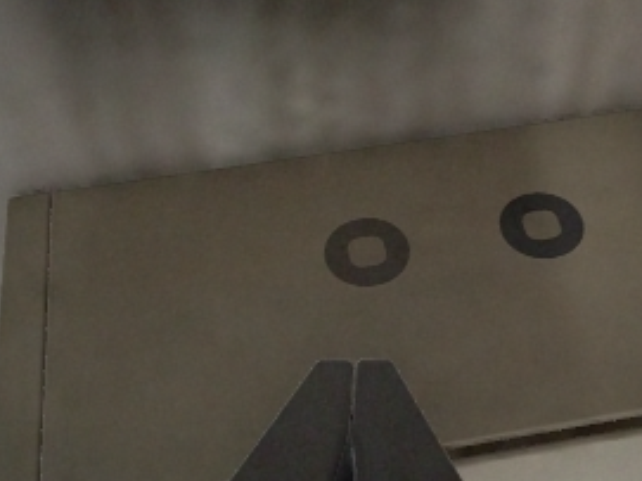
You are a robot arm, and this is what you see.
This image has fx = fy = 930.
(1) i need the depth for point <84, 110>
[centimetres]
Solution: ~15.3 cm
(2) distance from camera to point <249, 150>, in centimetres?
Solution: ~16.5 cm
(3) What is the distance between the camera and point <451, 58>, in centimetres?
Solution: ~15.4 cm
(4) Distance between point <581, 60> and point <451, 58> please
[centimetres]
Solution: ~2.4 cm
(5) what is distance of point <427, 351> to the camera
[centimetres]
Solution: ~14.0 cm
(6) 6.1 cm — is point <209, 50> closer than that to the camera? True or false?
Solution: false
